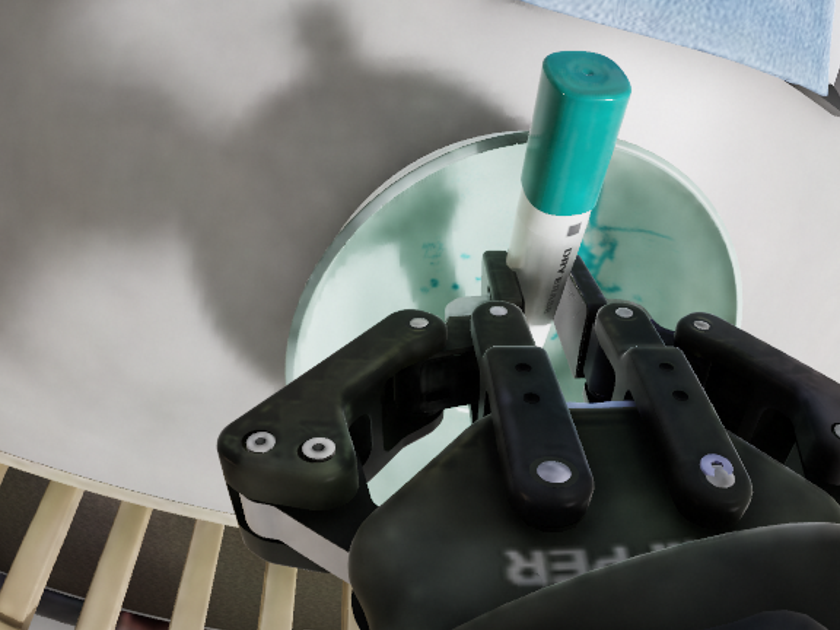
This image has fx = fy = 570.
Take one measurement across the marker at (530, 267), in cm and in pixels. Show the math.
Real size: about 1.8 cm
Edges: (506, 259), (567, 279)
Size in the image = sqrt((567 - 506)^2 + (279 - 259)^2) = 64 px
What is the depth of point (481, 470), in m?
0.086
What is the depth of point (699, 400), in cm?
8.9
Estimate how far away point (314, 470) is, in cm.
8.3
